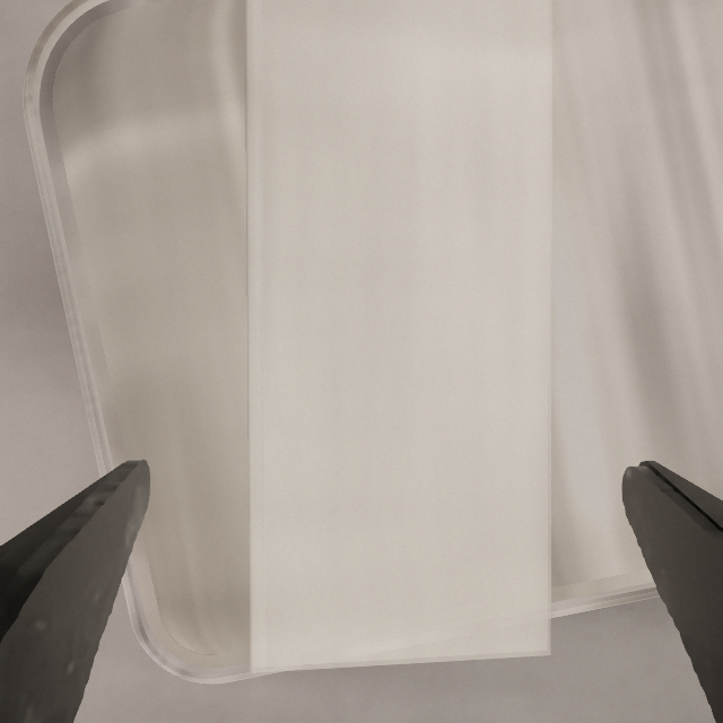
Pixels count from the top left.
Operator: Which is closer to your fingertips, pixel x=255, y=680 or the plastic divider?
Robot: Of pixel x=255, y=680 and the plastic divider, the one with less distance to the fingertips is the plastic divider.
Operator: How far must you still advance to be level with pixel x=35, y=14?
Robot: In the gripper's forward direction, the gap from the tips to pixel x=35, y=14 measures 5.8 inches.
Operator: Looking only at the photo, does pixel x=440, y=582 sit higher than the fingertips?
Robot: No.
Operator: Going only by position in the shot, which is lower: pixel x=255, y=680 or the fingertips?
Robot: In the shot, pixel x=255, y=680 appears lower than the fingertips.
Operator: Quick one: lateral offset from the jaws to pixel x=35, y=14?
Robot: The left-right offset of pixel x=35, y=14 with respect to the end effector is 4.0 inches left.
